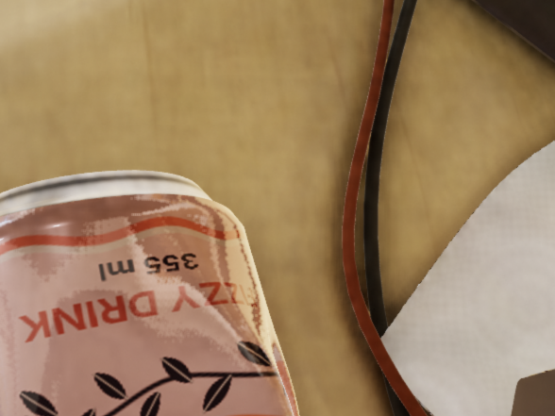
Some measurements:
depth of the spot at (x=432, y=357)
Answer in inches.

7.0 inches

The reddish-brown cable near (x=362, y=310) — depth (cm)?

17.5 centimeters

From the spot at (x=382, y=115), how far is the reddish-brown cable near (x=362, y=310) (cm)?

6.5 centimeters

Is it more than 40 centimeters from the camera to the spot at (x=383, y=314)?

no

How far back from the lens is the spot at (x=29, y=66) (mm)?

207 millimeters

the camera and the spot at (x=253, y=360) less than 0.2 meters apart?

yes

